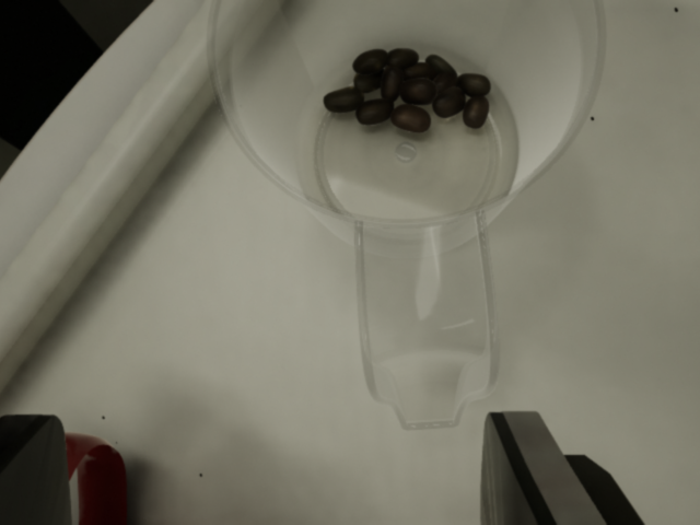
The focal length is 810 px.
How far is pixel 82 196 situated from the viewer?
228 millimetres

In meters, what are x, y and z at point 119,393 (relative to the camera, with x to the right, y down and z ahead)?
(-0.069, 0.039, 0.242)

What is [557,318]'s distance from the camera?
0.236 metres

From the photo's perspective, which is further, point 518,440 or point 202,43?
point 202,43

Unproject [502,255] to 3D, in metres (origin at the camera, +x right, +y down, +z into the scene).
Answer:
(0.046, -0.002, 0.240)

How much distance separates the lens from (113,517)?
0.223 metres

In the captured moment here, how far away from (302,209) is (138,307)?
58 millimetres

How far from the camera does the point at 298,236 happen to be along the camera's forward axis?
24.6 cm

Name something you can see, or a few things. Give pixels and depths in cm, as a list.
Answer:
- dark bean (419, 91): 24.0 cm

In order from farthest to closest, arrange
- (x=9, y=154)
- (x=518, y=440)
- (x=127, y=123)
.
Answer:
1. (x=9, y=154)
2. (x=127, y=123)
3. (x=518, y=440)

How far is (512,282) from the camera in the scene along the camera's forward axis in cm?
23.9

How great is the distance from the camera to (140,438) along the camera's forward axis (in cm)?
23.9

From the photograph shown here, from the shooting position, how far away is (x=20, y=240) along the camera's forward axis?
0.847 ft

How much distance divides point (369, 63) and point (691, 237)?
10.9 centimetres

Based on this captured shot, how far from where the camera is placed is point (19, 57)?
43.5cm

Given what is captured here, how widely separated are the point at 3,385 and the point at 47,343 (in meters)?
0.017

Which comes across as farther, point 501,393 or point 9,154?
point 9,154

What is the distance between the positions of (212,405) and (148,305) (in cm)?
3.6
